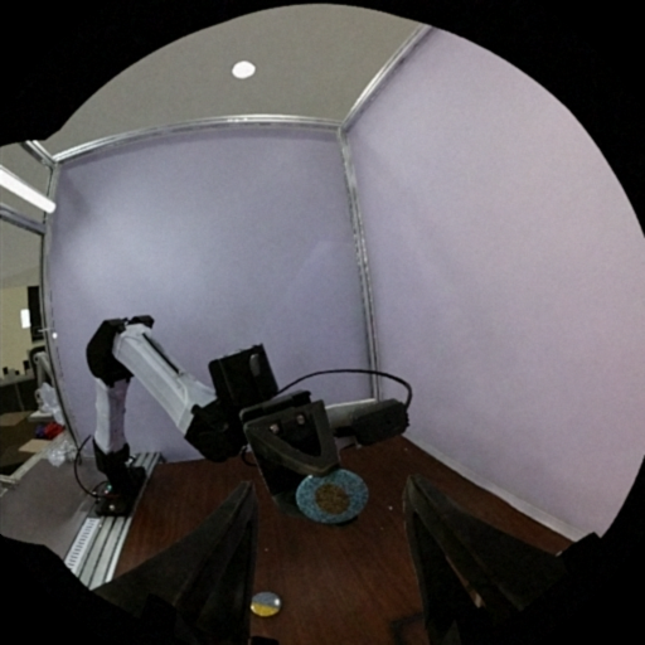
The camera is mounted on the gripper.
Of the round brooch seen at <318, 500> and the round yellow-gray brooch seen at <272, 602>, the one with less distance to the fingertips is the round brooch.
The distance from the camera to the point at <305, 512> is 13.5 centimetres.
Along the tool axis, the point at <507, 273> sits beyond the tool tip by 30.0 centimetres.
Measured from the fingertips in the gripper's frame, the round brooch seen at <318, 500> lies 0.4 centimetres left, 5.5 centimetres down and 3.7 centimetres forward.
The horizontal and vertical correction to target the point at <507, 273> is 31.6 centimetres right and 6.4 centimetres up.
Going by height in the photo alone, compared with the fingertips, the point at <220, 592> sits lower.
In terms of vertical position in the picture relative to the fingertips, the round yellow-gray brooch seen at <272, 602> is further down.
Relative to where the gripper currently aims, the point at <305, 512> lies 1.2 centimetres left and 6.5 centimetres down.
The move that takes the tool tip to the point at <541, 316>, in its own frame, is 34.1 centimetres right, 0.8 centimetres up and 22.8 centimetres forward.
